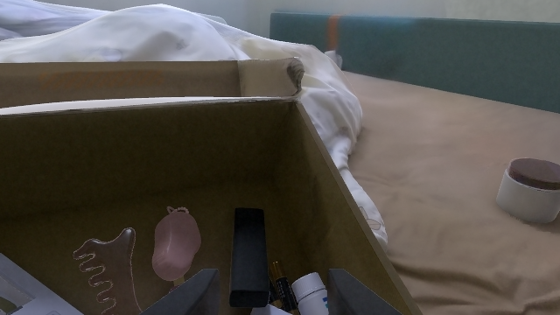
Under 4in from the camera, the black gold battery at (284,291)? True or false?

False.

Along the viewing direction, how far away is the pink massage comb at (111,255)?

The distance from the camera to the pink massage comb at (111,255) comes out to 9.0in.

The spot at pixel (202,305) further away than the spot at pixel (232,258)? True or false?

False.

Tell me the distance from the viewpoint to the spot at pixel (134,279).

By my estimate, the spot at pixel (134,279) is 9.0in from the camera.

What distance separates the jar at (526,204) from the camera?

The jar at (526,204) appears at a camera distance of 15.1in.

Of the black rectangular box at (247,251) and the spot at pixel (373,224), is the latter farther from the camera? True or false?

True.

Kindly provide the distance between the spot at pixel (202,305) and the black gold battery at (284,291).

Taking depth into account, the spot at pixel (202,305) and the black gold battery at (284,291) are 7.4in apart.

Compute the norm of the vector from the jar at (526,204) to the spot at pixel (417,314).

A straight line from the jar at (526,204) to the spot at pixel (417,314) would be 12.8in long.

